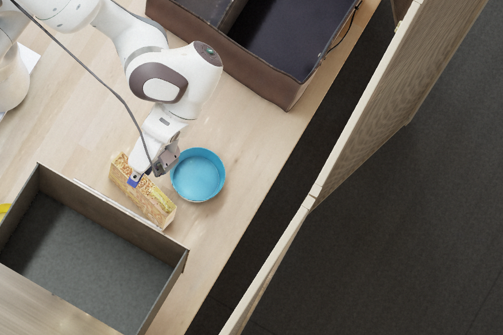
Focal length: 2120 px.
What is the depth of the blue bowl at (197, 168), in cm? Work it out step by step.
Real size ≈ 12.1 cm
Edges: (184, 199), (212, 151)
Size in pixels = √((212 − 184)² + (199 − 151)²) = 56 px
Distance = focal length × real size ÷ size in pixels = 2120 × 12.1 ÷ 56 = 458.1 cm
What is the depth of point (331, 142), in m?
5.34
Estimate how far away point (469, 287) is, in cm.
527.7
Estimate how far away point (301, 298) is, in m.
5.24
